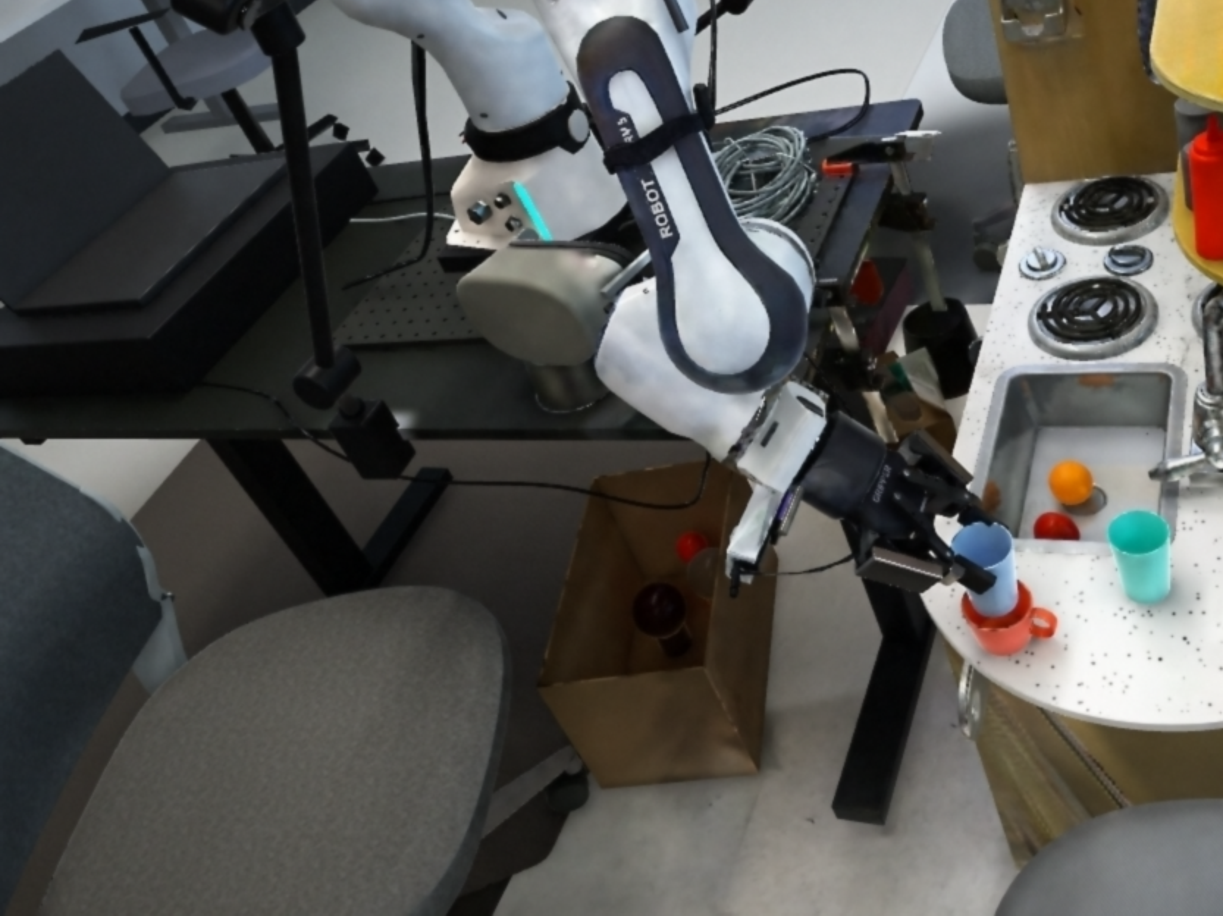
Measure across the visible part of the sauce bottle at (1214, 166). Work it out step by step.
True size ≈ 11.3 cm
Edges: (1211, 114), (1220, 261)
Size in pixels = √((1220 − 1211)² + (261 − 114)²) = 147 px
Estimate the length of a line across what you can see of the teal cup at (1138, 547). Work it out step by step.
True size ≈ 7.6 cm
Edges: (1138, 511), (1138, 603)
Size in pixels = 603 − 511 = 92 px
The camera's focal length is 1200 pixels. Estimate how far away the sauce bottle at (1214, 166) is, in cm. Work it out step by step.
Distance = focal length × true size ÷ size in pixels = 1200 × 11.3 ÷ 147 = 92.2 cm
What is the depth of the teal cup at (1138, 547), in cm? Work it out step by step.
Distance = focal length × true size ÷ size in pixels = 1200 × 7.6 ÷ 92 = 99.1 cm
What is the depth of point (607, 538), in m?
1.844
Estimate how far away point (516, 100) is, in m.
1.240
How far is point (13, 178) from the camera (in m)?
1.606
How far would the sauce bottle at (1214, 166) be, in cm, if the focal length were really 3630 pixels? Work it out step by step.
Distance = focal length × true size ÷ size in pixels = 3630 × 11.3 ÷ 147 = 279.0 cm
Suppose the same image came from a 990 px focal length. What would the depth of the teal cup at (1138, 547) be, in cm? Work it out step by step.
Distance = focal length × true size ÷ size in pixels = 990 × 7.6 ÷ 92 = 81.8 cm
